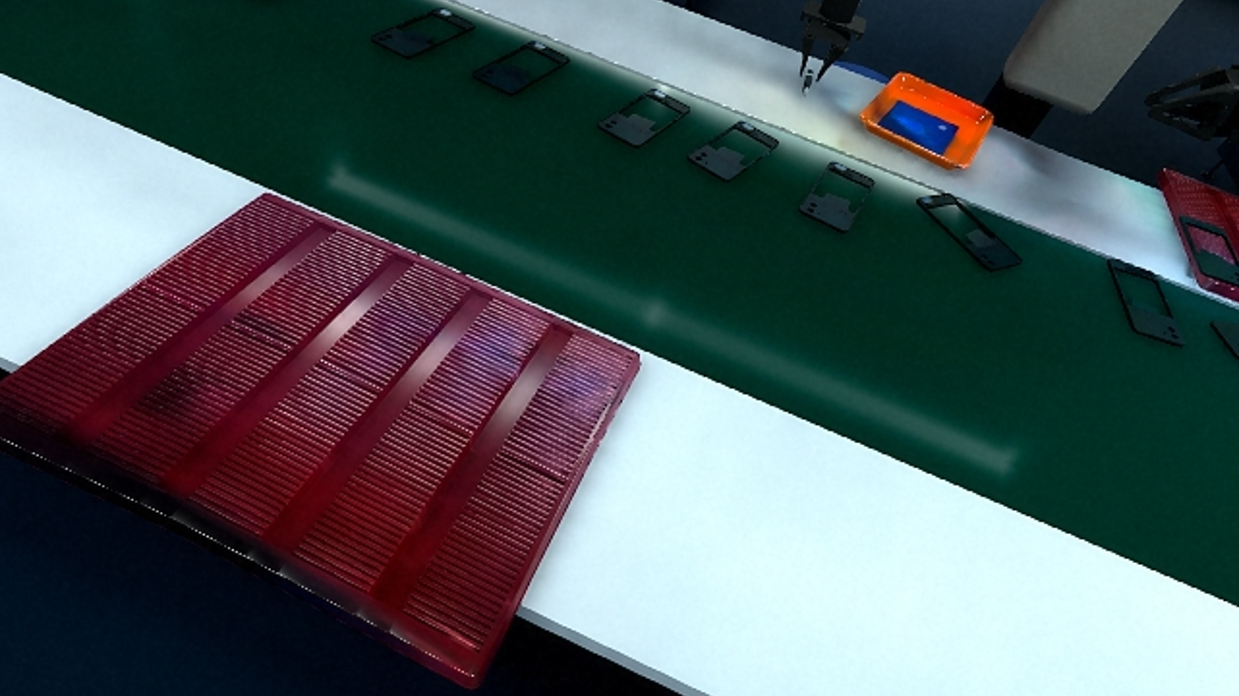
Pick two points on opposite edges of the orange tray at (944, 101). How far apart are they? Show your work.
Real size ~ 19.0 cm
Edge pixels: (877, 96), (979, 146)
Size in pixels = sqrt((979 - 877)**2 + (146 - 96)**2) = 114 px
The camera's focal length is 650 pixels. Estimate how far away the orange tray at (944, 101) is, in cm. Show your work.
Distance = focal length * real size / size in pixels = 650 * 19.0 / 114 = 108.3 cm
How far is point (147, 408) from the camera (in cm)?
52.1
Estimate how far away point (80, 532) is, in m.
1.17
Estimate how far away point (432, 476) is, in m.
0.54
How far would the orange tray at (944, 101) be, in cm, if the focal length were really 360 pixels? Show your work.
Distance = focal length * real size / size in pixels = 360 * 19.0 / 114 = 60.0 cm
